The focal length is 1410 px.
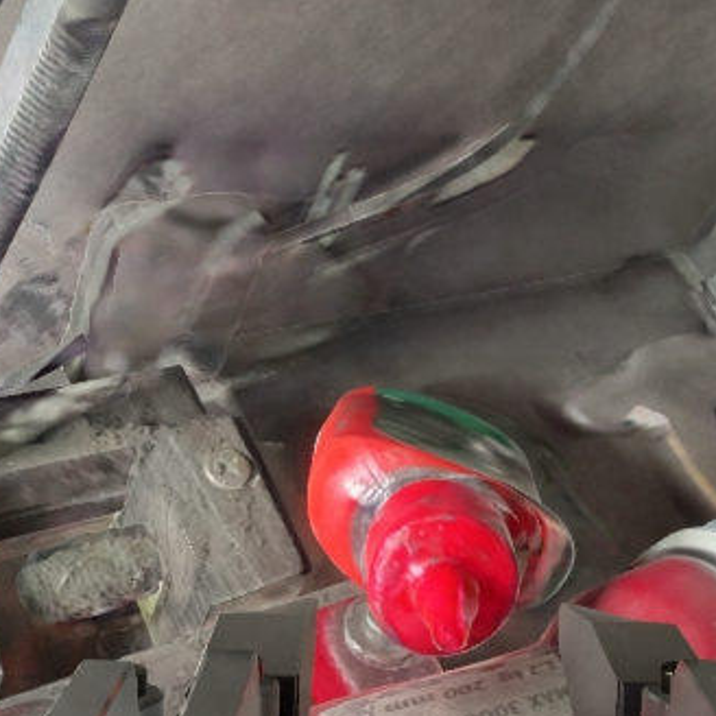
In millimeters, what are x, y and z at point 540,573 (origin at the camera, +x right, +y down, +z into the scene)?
(37, 44, 286)

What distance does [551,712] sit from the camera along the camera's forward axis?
24.4cm

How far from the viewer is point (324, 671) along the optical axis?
0.279 m

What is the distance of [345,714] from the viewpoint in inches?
9.21

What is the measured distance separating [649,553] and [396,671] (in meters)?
0.058

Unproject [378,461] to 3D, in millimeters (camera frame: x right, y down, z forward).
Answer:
(4, 21, 283)

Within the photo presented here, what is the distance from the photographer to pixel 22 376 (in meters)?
0.325

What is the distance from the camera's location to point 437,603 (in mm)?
233

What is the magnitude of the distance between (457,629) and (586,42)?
6.74 inches

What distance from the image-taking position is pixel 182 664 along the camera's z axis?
281 mm

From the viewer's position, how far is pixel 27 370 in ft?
1.068

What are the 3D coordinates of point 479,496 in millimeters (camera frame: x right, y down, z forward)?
(23, 26, 263)

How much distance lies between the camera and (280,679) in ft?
0.561

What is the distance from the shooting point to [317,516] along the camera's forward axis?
0.946 feet

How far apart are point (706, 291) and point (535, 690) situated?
0.244 metres
